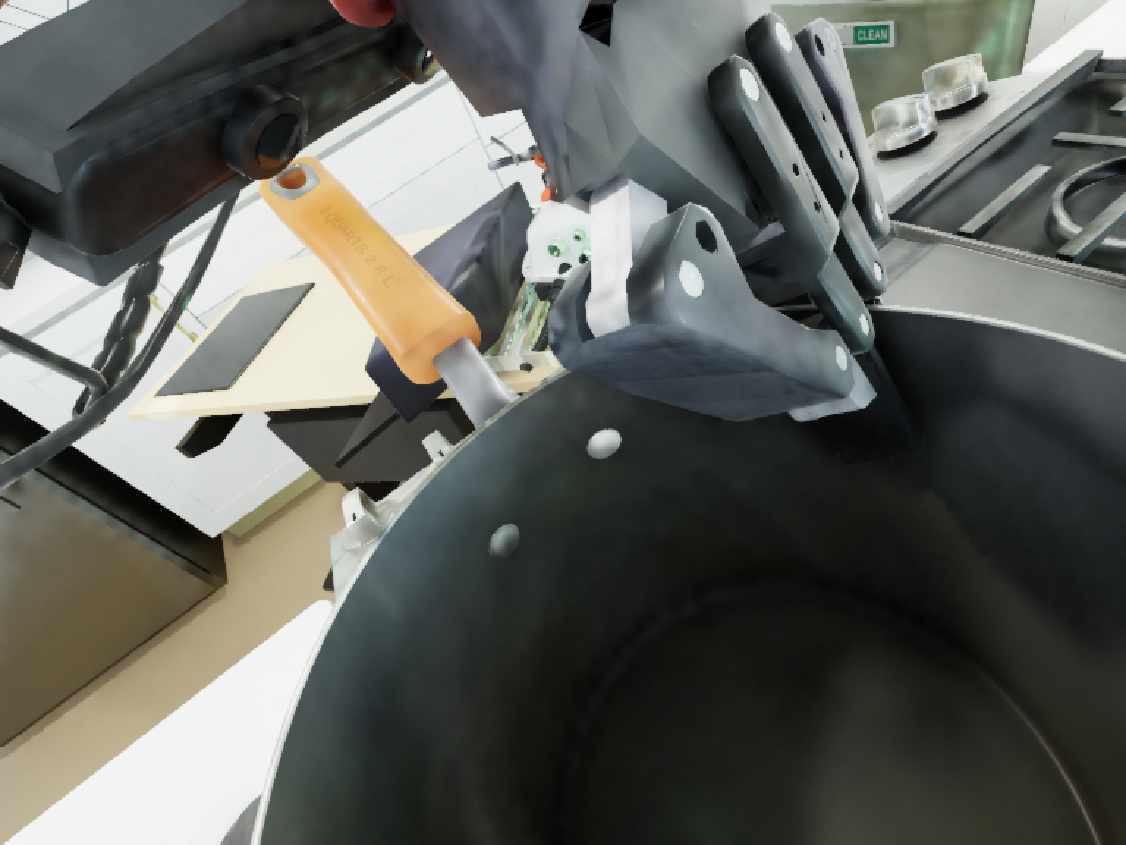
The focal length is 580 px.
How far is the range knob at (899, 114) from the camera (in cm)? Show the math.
Actual size ≈ 4.5 cm
Endpoints: (895, 98), (908, 144)
Apparent size = √((908 − 895)² + (144 − 98)²) = 48 px
Distance from the camera = focal length × actual size / apparent size = 580 × 4.5 / 48 = 54.4 cm
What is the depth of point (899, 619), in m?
0.21
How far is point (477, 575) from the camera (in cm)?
16.5
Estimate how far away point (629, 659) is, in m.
0.23
